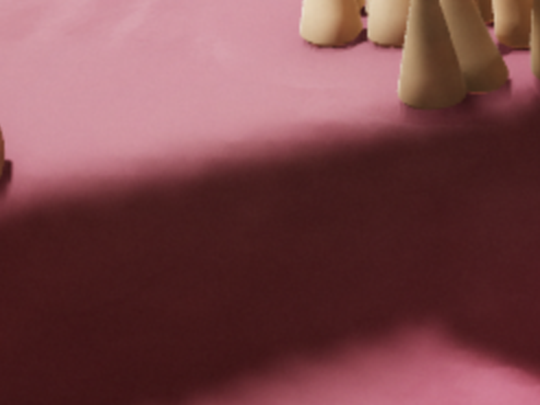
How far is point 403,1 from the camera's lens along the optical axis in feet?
1.40

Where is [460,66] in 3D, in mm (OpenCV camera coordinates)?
(52, -37, 396)

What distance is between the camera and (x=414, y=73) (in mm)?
392

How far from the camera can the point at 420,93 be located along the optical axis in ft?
1.29

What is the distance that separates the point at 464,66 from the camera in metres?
0.40

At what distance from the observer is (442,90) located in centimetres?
39.2

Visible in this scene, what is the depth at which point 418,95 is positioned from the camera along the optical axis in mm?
393

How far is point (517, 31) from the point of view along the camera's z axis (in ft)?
1.37

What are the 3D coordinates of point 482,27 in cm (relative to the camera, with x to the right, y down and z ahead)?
(5.8, -4.8, 39.8)

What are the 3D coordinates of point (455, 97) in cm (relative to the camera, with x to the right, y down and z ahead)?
(5.0, -2.9, 39.4)

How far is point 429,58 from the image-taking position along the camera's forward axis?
0.39 metres

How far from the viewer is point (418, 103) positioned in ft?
1.29
